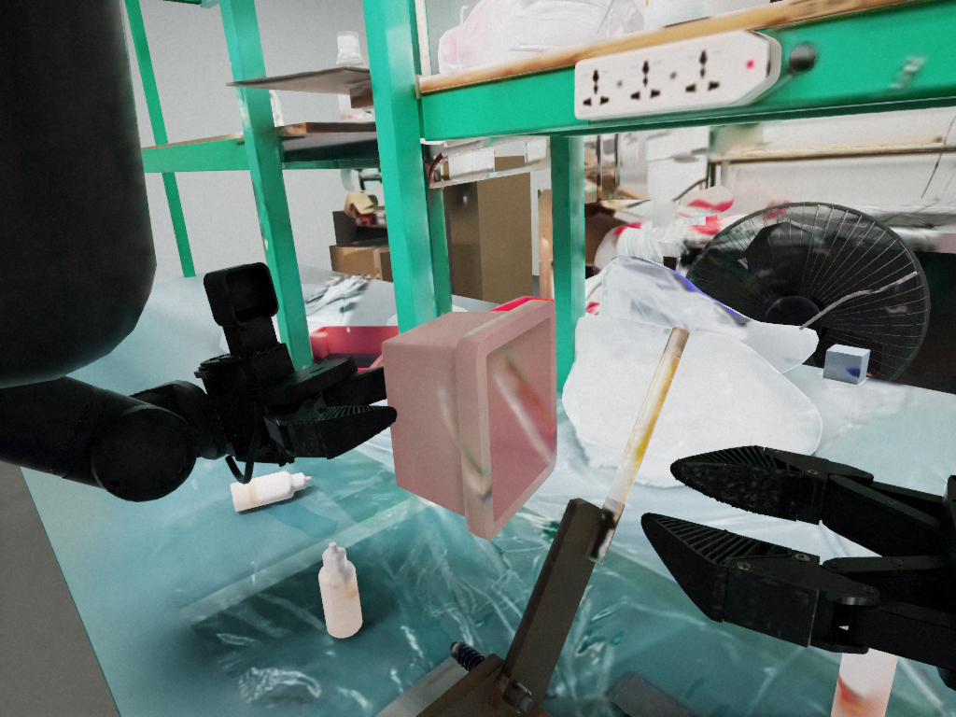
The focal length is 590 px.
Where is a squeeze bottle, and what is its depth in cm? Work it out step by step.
Position in the image: (333, 595)
Opposite edges: (321, 592), (357, 587)
Size in the image = sqrt((357 - 321)^2 + (592 - 587)^2) = 36 px
Physical size ≈ 3.4 cm
Depth = focal length * physical size / size in the image = 590 * 3.4 / 36 = 55.7 cm
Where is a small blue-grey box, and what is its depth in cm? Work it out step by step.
Position in the image: (839, 358)
Opposite edges: (843, 381), (849, 346)
Size in the image = sqrt((849 - 843)^2 + (381 - 346)^2) = 36 px
Physical size ≈ 7.0 cm
Depth = focal length * physical size / size in the image = 590 * 7.0 / 36 = 114.7 cm
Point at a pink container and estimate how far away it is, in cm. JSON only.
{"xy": [450, 376], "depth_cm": 35.2}
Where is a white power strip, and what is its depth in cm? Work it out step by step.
Position in the image: (706, 64)
Opposite edges: (575, 88), (781, 62)
Size in the image = sqrt((781 - 575)^2 + (88 - 62)^2) = 208 px
Physical size ≈ 17.8 cm
Depth = focal length * physical size / size in the image = 590 * 17.8 / 208 = 50.5 cm
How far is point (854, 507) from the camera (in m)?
0.289
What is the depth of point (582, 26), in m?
0.596
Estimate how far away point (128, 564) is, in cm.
71.3
